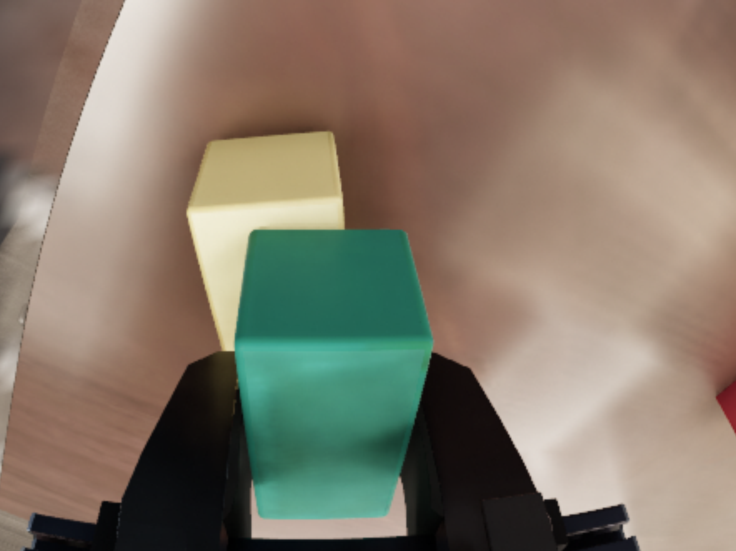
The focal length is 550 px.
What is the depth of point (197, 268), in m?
0.142
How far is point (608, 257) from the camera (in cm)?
14.2
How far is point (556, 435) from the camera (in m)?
0.191
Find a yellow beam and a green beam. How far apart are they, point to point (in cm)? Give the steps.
Yellow beam: at (222, 207), depth: about 9.8 cm
Green beam: at (322, 378), depth: about 8.0 cm
Gap in the image plane: about 3.1 cm
Depth gap = 9.8 - 8.0 = 1.8 cm
Straight-line distance = sqrt(gap in the image plane^2 + depth gap^2) = sqrt(3.1^2 + 1.8^2) = 3.6 cm
